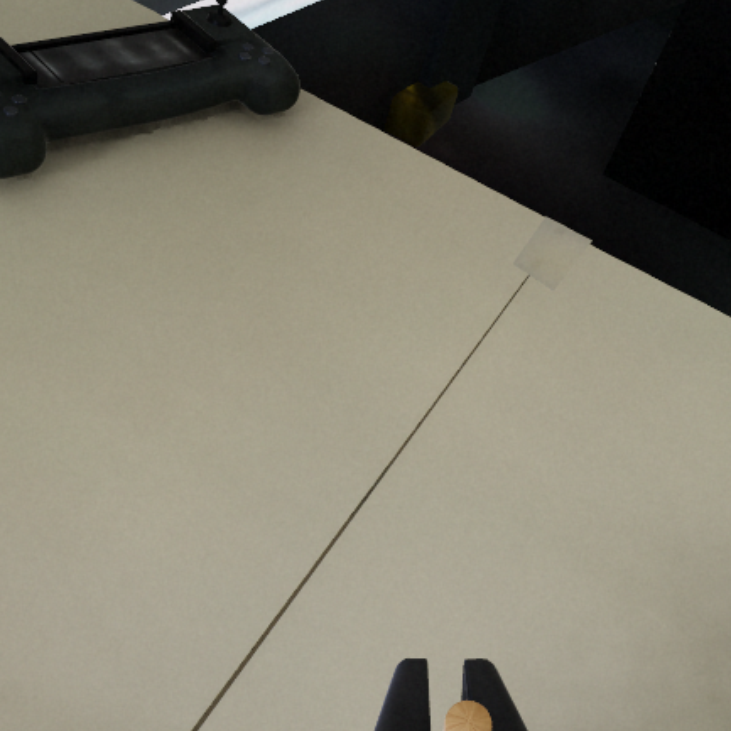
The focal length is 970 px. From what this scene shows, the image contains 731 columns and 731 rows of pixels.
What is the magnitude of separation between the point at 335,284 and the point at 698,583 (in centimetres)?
24.4

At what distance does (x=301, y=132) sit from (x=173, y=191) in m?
0.111

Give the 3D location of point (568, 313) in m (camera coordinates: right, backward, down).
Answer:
(0.119, -0.564, -0.031)

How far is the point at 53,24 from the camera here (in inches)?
25.59

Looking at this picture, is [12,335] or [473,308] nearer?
[12,335]

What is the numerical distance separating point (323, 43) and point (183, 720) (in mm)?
1516

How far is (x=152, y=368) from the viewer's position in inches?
18.16

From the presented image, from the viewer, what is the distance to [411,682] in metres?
0.103

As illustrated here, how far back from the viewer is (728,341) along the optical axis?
58.1cm

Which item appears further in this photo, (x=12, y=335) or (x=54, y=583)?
(x=12, y=335)

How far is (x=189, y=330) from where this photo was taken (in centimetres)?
48.5

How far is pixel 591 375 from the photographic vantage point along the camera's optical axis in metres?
0.530

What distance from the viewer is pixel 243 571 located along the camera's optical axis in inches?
15.55

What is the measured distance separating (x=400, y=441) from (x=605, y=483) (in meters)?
0.106

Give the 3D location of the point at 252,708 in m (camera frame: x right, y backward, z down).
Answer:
(-0.042, -0.355, 0.128)

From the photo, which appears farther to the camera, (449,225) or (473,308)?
(449,225)

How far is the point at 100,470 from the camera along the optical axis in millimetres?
415
